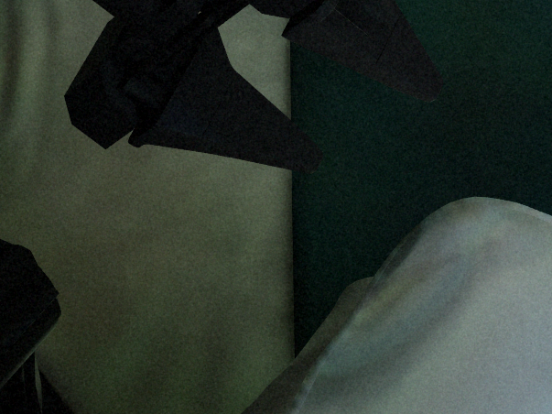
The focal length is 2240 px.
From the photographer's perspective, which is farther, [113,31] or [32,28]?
[32,28]

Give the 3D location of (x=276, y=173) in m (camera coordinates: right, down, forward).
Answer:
(0.000, -0.021, 1.402)

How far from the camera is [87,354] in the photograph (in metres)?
1.323

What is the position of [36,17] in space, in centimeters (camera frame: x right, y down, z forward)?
(-15.9, -12.6, 148.7)

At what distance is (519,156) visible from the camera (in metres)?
1.398

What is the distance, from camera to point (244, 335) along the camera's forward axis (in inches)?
52.31

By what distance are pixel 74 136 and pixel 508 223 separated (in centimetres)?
54.6

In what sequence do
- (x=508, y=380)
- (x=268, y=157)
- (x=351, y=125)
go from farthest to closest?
(x=351, y=125)
(x=268, y=157)
(x=508, y=380)

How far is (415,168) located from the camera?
54.86 inches

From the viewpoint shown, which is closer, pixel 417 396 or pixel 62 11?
pixel 417 396

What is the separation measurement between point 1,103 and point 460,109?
0.295 metres

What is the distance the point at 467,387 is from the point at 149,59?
7.30 inches

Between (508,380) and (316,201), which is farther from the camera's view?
(316,201)

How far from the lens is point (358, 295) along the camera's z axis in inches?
41.34

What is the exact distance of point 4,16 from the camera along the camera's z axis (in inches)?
58.58

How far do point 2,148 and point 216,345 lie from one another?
206 millimetres

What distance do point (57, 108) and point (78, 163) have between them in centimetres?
4.8

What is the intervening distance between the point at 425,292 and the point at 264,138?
9.4cm

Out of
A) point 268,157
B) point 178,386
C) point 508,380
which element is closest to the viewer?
point 508,380

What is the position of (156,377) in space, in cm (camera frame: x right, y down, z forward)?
(-7.0, 10.0, 131.2)

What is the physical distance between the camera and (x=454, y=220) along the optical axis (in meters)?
0.946

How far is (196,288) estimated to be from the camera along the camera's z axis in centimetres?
135.0

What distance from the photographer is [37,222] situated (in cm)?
138.4
